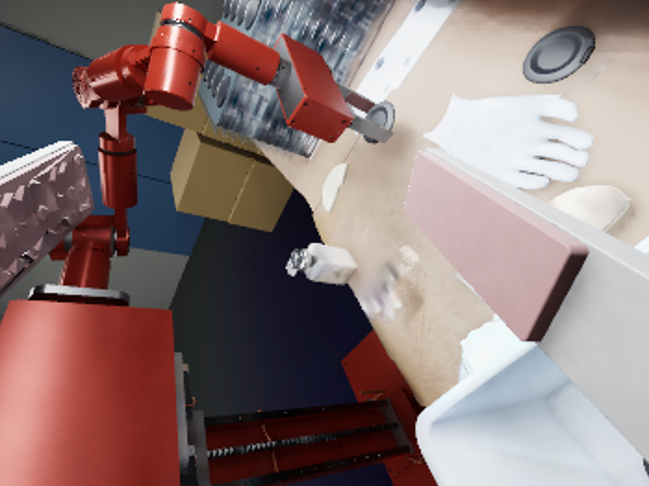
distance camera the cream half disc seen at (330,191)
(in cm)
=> I'd estimate 68.9 cm.
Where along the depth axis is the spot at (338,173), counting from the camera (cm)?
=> 68.0 cm or so.
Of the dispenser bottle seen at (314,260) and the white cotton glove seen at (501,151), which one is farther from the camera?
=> That would be the dispenser bottle.
